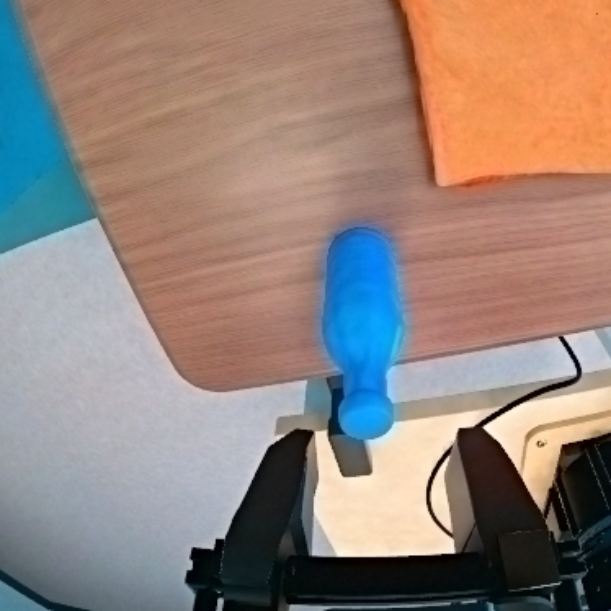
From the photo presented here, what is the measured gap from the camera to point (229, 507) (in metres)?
1.735

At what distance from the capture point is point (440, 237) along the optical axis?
21.1 centimetres

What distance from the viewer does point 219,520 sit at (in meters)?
1.819

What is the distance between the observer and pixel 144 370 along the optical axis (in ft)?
4.222

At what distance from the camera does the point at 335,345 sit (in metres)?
0.158

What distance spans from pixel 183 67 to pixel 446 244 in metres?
0.149

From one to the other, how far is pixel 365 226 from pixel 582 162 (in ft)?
0.351

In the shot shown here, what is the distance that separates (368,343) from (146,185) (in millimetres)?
135

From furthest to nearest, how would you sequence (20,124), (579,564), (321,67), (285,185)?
(20,124)
(285,185)
(321,67)
(579,564)

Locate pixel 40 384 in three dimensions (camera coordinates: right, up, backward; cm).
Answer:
(-94.1, -26.2, -138.4)

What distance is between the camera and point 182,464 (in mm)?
1570

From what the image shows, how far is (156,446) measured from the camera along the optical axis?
151.7 centimetres

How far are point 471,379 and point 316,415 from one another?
3.317ft

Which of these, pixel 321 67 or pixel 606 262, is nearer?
pixel 321 67

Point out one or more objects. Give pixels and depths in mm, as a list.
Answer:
- blue bottle [358,273]: 176 mm
- orange cloth [494,51]: 147 mm

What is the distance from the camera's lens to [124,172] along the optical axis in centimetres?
20.4

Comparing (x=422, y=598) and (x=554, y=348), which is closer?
(x=422, y=598)

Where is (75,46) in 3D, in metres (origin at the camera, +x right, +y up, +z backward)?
(-0.109, 0.119, -0.167)
